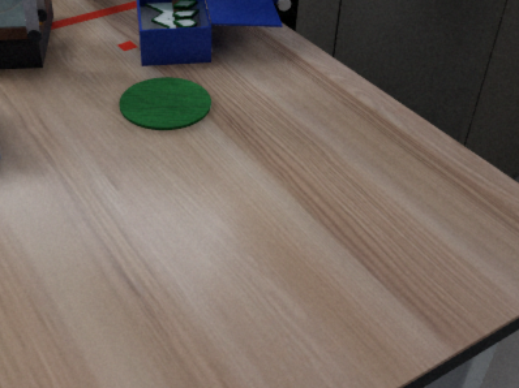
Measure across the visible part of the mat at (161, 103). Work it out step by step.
Real size ≈ 10.4 cm
Edge pixels: (118, 103), (211, 103)
Apparent size = 211 − 118 = 93 px
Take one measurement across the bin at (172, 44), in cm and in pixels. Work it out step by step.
Real size ≈ 19.9 cm
Edge pixels: (138, 22), (287, 9)
Apparent size = √((287 − 138)² + (22 − 9)²) = 150 px
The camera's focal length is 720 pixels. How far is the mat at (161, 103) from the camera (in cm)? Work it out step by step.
Depth = focal length × real size / apparent size = 720 × 10.4 / 93 = 80.5 cm
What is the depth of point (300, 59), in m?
0.893
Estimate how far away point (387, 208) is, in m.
0.676
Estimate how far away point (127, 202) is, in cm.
68.5
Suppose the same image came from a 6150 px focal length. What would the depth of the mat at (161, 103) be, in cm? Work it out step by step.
Depth = focal length × real size / apparent size = 6150 × 10.4 / 93 = 687.7 cm
